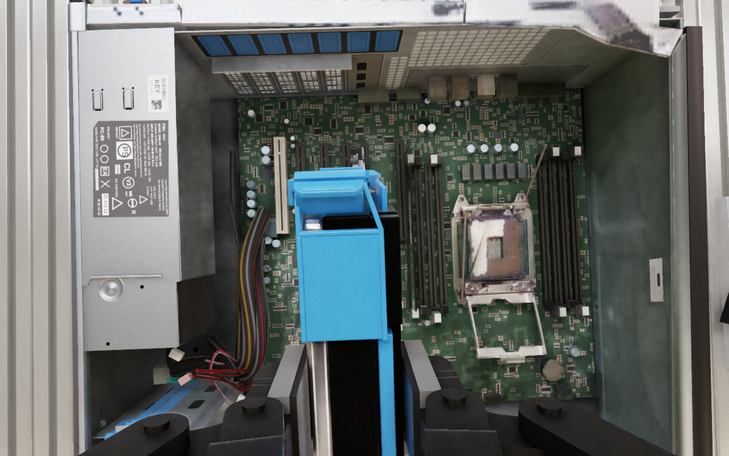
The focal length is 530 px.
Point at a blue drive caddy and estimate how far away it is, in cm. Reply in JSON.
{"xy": [342, 205], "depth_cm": 12.3}
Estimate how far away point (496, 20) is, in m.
0.354
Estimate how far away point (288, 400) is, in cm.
11.8
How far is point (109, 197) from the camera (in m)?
0.344
